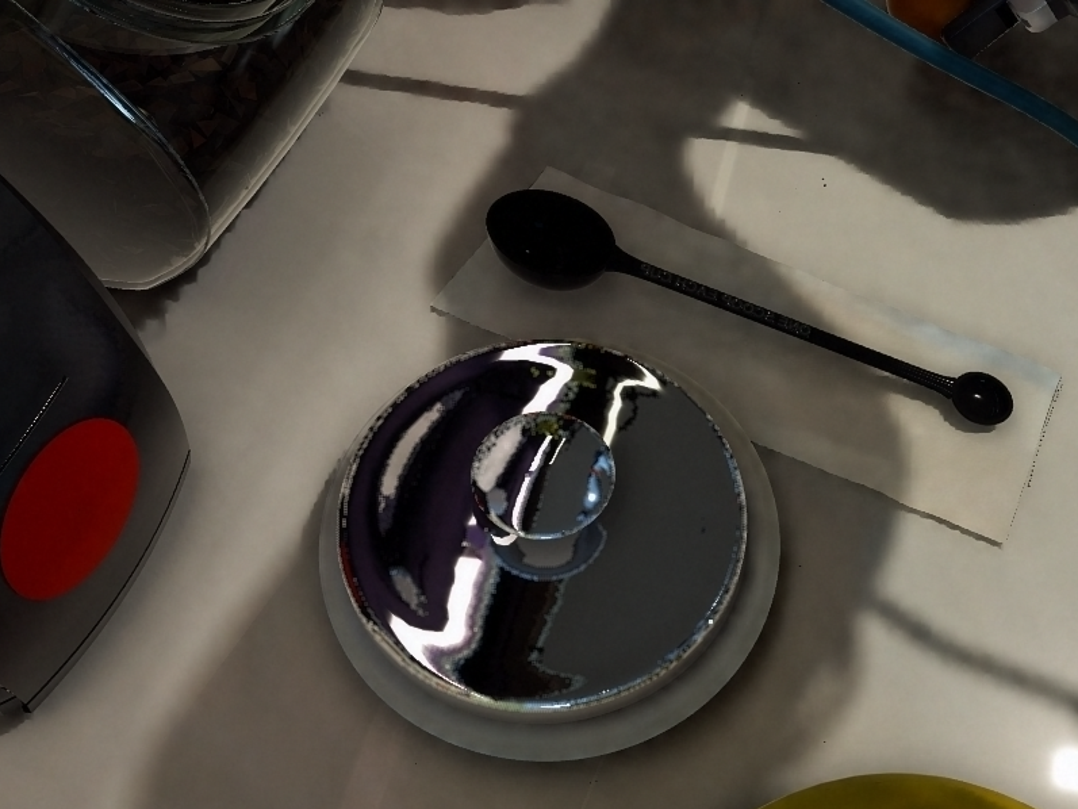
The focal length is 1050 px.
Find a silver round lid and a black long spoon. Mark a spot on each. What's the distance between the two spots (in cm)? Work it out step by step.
Silver round lid: at (516, 551), depth ≈ 31.9 cm
Black long spoon: at (520, 222), depth ≈ 40.9 cm
Difference across the image ≈ 11.9 cm
Depth difference = 40.9 − 31.9 = 9.0 cm
Distance = √(difference across the image² + depth difference²) = √(11.9² + 9.0²) = 14.9 cm
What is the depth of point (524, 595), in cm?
31.3
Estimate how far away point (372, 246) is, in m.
0.42
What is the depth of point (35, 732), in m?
0.32
